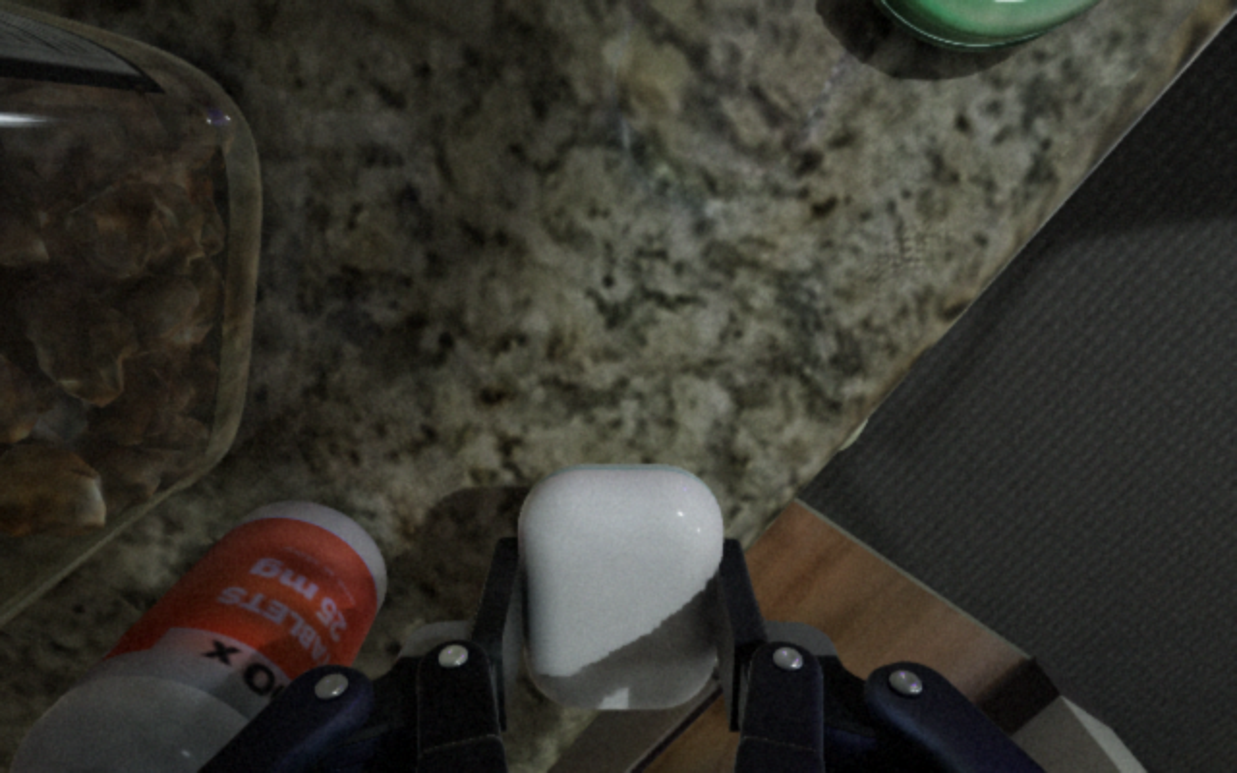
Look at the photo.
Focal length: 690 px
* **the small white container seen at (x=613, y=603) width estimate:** 1.7 inches.
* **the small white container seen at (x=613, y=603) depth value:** 5.7 inches.
